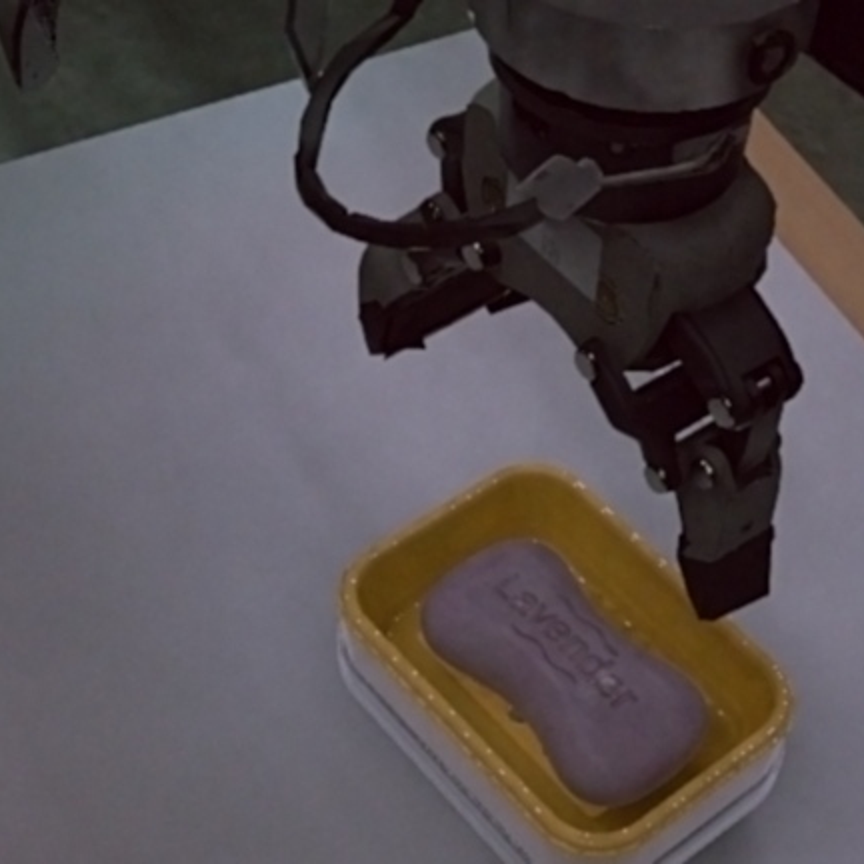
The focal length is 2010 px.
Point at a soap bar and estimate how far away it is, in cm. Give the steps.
Position in the image: (553, 645)
Endpoints: (458, 564), (671, 777)
Apparent size = √((671 − 458)² + (777 − 564)²) = 301 px
Real size ≈ 9.5 cm
Depth = focal length × real size ÷ apparent size = 2010 × 9.5 ÷ 301 = 63.4 cm
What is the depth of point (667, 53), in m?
0.392
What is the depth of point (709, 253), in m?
0.440
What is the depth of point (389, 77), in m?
0.849
